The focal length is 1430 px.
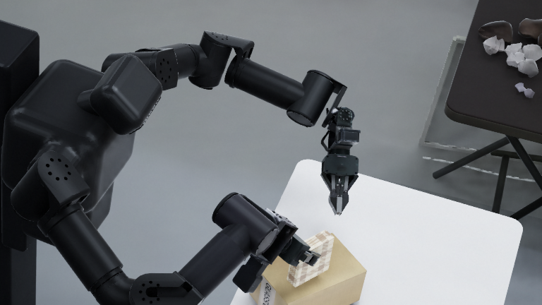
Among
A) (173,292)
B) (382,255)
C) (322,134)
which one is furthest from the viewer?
(322,134)

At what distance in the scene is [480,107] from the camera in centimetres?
407.5

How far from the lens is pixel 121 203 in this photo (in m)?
4.705

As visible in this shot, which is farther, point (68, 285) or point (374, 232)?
point (68, 285)

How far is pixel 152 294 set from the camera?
2.744m

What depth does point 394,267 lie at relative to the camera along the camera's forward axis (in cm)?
343.9

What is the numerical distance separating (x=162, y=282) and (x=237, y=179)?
2.139 metres

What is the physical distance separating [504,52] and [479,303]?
115.1cm

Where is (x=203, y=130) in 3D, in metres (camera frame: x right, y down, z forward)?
(-0.238, -0.078, 5.046)

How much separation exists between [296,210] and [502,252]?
0.521m

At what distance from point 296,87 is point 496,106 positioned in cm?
92.0

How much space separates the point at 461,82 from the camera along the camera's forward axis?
13.642 feet

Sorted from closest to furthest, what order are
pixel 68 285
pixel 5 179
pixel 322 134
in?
1. pixel 5 179
2. pixel 68 285
3. pixel 322 134

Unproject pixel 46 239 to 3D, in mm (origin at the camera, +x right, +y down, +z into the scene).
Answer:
(-484, 188, 3091)

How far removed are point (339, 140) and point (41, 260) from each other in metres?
1.523

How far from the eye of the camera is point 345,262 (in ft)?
10.739

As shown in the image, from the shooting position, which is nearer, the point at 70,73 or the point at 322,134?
the point at 70,73

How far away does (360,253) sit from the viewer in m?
3.462

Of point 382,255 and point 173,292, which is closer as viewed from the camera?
point 173,292

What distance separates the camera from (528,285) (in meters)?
4.604

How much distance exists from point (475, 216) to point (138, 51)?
0.992m

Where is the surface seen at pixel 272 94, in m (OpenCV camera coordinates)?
(0.003, -0.136, 3.383)

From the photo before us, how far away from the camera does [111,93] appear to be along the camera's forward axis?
2810 millimetres
